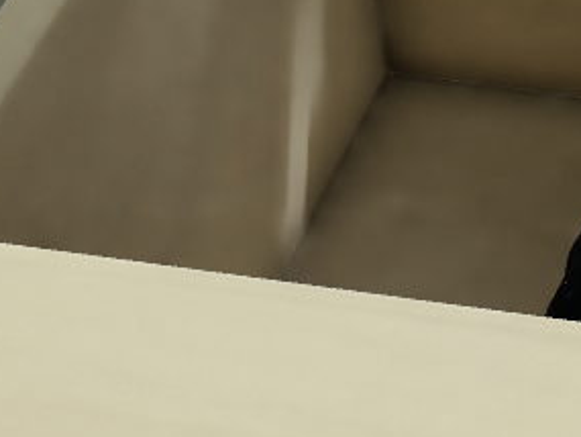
(1) What's the camera depth reading for the spot at pixel (506, 256), in m? Number only.
Solution: 0.644
(2) Less than 1.1 m between the lens and the spot at pixel (453, 3)? Yes or no?
Solution: yes
(3) The spot at pixel (453, 3) from the spot at pixel (537, 133), distance, in m? Number only.
Solution: 0.025
(4) From the camera, how far is the spot at pixel (198, 248), in m? Number only.
Solution: 0.615
(5) How far do you reckon the spot at pixel (198, 248) is from the spot at pixel (190, 39), in m? Number only.
Solution: 0.034
(6) I'm trying to tell which is farther from the camera, the spot at pixel (537, 133) or the spot at pixel (107, 148).
Solution: spot at pixel (537, 133)
(7) If I drew a straight line from the spot at pixel (506, 256) to the spot at pixel (351, 203), how long would it be, in m? Number only.
Solution: 0.030
(8) Check whether the distance from the camera to the spot at pixel (351, 203) exceeds 1.5 m. Yes or no?
Solution: no
